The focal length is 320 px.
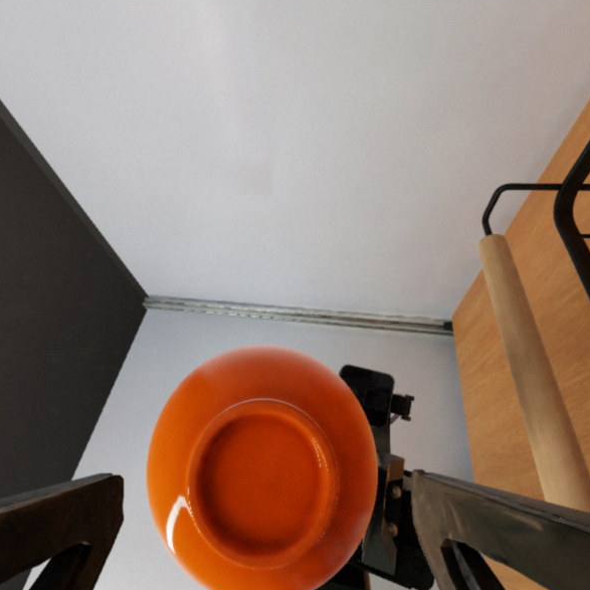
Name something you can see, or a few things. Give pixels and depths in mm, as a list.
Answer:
- black wire dish rack [530, 357]: 191 mm
- bowl [248, 494]: 112 mm

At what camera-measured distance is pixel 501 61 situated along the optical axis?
0.46m

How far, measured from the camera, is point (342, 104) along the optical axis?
51.9 centimetres

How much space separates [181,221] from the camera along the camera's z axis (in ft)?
2.52

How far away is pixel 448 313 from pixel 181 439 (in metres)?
0.93

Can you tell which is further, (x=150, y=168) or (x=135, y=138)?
(x=150, y=168)

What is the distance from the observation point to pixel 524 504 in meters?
0.05

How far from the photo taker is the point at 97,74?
0.52 meters

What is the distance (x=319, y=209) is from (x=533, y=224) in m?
0.37

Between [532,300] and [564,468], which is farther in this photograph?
[532,300]

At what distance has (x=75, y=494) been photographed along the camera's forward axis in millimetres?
58

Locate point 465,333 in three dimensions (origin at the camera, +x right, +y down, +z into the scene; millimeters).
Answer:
(406, 95, 808)

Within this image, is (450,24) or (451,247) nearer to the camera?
(450,24)

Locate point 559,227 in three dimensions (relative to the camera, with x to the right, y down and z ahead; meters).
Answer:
(0.187, -0.047, 0.249)

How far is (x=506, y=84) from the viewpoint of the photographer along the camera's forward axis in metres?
0.48

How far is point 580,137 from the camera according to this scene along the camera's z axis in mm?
484

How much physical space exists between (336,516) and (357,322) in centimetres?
85.3

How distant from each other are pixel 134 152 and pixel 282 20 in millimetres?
365
